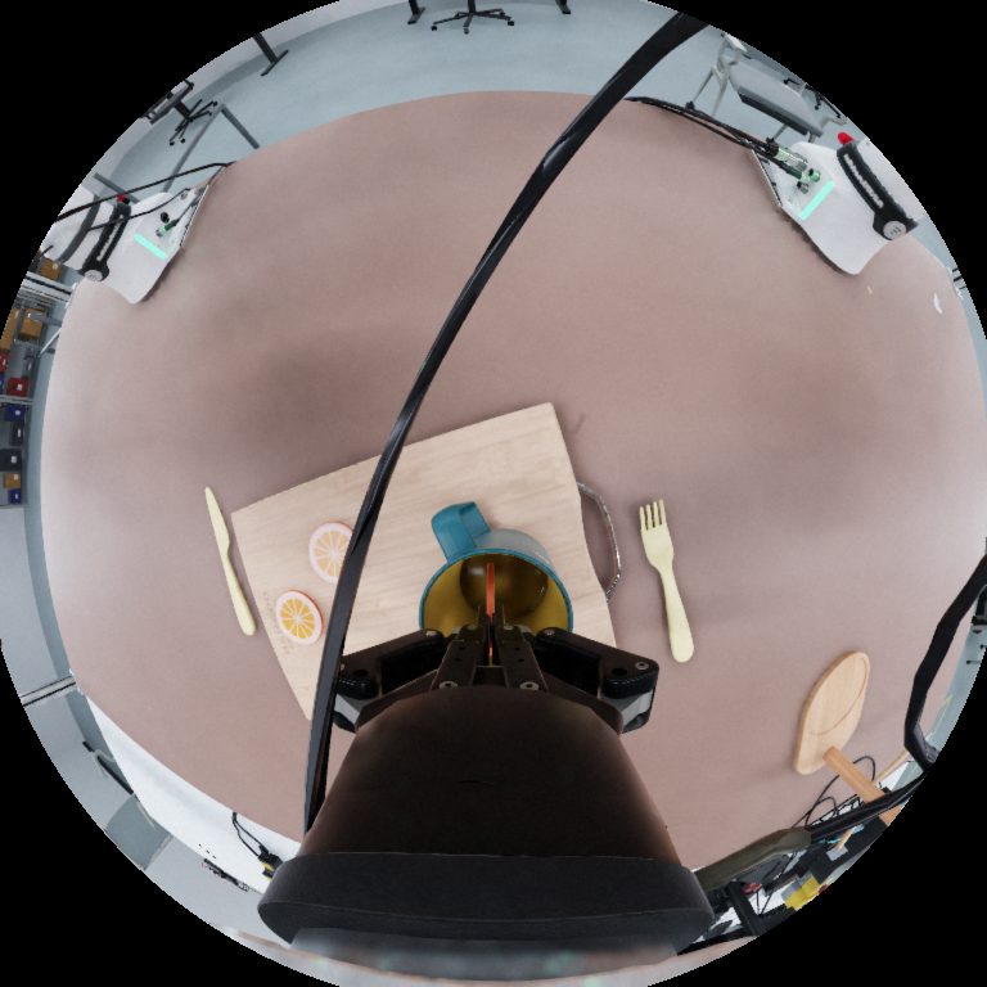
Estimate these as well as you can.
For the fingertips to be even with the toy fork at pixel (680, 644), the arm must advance 2.7 inches.
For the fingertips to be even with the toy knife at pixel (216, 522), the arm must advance 4.5 inches.
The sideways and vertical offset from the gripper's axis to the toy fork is 6.7 inches to the right and 2.6 inches down.
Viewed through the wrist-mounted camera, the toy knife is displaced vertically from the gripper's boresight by 1.5 inches up.
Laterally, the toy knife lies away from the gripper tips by 12.1 inches to the left.
